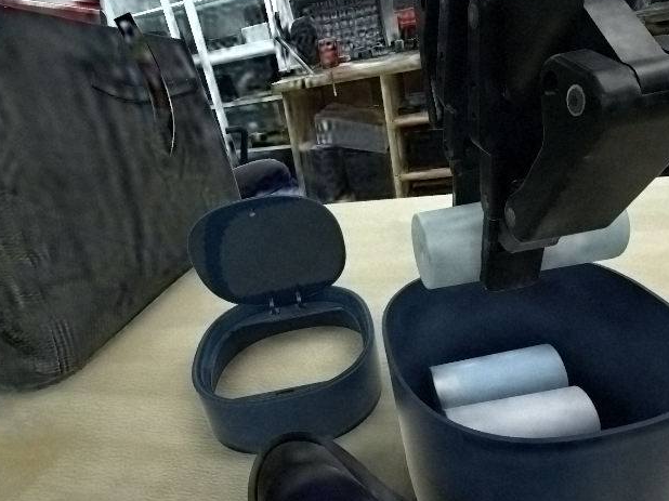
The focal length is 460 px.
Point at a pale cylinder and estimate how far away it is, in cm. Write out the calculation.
Location: (458, 238)
Edge pixels: (444, 207), (457, 284)
Span in the image = sqrt((457 - 444)^2 + (284 - 207)^2) = 78 px
Physical span: about 3.2 cm
Depth = focal length * physical span / span in the image = 460 * 3.2 / 78 = 18.9 cm
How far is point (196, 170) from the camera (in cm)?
57.7
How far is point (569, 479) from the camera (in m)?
0.168
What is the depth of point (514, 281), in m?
0.179
